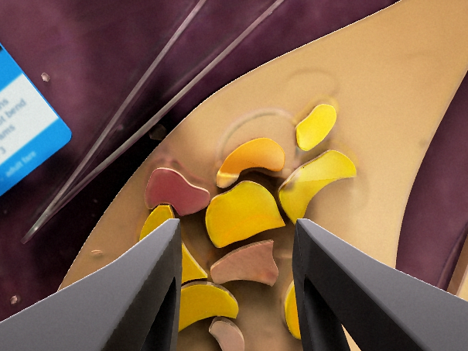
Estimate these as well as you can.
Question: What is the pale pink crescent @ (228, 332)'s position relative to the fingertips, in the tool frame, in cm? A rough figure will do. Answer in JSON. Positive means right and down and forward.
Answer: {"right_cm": 0, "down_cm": 5, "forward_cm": 2}

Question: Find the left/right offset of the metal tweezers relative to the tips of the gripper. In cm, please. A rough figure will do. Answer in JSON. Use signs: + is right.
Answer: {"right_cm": -6}

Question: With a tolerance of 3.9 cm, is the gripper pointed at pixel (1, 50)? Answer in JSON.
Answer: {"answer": false}

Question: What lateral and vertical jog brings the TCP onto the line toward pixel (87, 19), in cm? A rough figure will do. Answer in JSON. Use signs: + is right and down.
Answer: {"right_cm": -5, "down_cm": -4}

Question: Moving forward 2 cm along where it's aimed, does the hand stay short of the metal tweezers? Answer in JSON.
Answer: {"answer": true}

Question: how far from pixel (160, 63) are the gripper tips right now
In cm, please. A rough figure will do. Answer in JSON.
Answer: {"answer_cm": 7}

